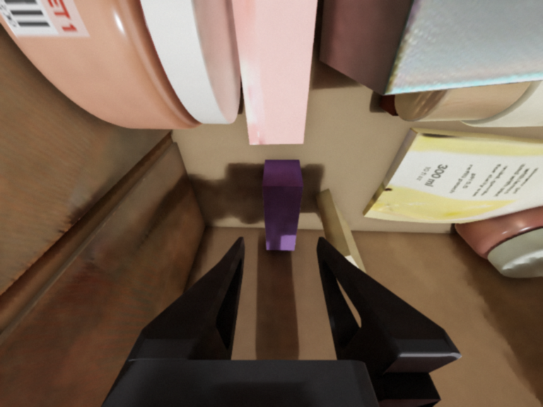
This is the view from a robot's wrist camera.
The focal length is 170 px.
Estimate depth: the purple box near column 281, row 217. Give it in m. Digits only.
0.187
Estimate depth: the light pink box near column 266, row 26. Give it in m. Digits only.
0.098
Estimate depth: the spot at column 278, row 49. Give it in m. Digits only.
0.105
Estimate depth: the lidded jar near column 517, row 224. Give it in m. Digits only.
0.188
